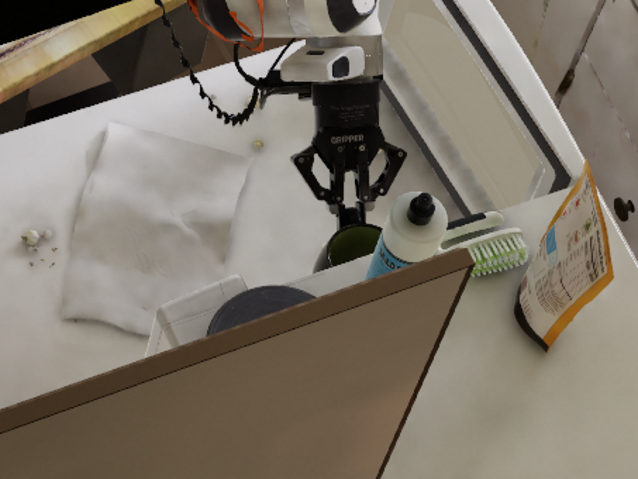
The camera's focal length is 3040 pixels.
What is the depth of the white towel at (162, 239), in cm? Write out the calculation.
True span ≈ 18.0 cm
Endpoints: (77, 217), (225, 256)
Span in pixels = √((225 − 77)² + (256 − 217)²) = 153 px
Distance = focal length × true span / span in pixels = 3040 × 18.0 / 153 = 357.6 cm
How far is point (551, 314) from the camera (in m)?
3.23
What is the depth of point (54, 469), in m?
2.33
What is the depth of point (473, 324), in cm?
327.4
